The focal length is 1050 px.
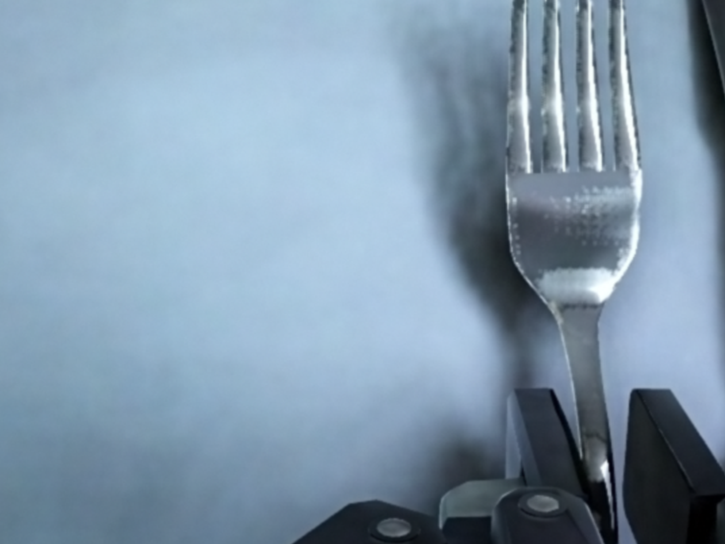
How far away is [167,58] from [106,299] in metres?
0.051

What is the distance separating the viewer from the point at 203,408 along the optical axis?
192mm

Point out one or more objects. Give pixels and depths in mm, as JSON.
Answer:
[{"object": "fork", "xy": [595, 232], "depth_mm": 179}]

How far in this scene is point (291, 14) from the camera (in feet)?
0.706

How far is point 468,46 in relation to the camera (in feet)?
0.698

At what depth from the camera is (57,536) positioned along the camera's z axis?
0.185 metres

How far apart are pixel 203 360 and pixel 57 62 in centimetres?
6.9

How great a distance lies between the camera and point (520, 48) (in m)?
0.180

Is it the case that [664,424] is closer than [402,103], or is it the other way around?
[664,424]

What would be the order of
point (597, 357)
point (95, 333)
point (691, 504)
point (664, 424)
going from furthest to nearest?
point (95, 333)
point (597, 357)
point (664, 424)
point (691, 504)

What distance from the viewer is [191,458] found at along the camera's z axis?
18.9 centimetres

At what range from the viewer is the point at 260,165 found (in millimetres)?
206

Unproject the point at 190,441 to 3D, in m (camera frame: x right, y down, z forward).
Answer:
(-0.031, 0.031, 0.190)

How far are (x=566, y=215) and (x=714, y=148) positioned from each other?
0.152ft

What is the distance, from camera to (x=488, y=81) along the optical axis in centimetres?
21.0

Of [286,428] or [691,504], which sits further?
[286,428]

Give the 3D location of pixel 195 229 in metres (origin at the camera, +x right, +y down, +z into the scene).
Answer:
(-0.032, -0.008, 0.202)

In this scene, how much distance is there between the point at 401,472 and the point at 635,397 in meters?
0.046
